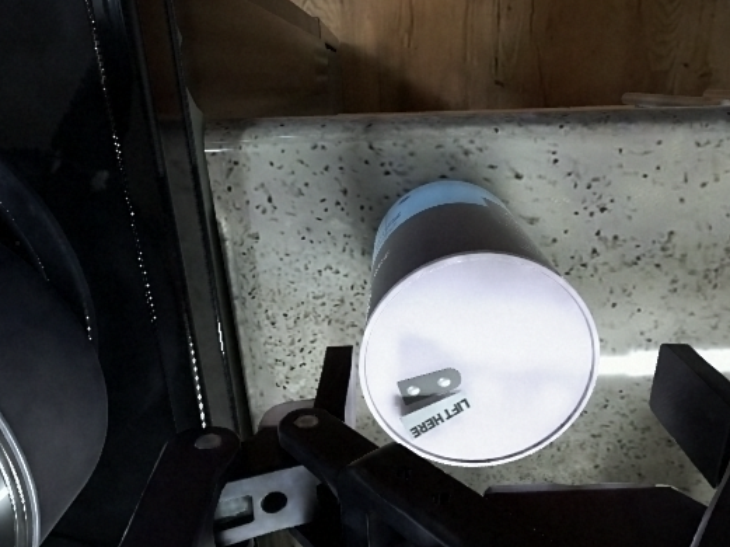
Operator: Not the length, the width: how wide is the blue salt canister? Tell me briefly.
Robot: The blue salt canister is approximately 8.3 centimetres in width.
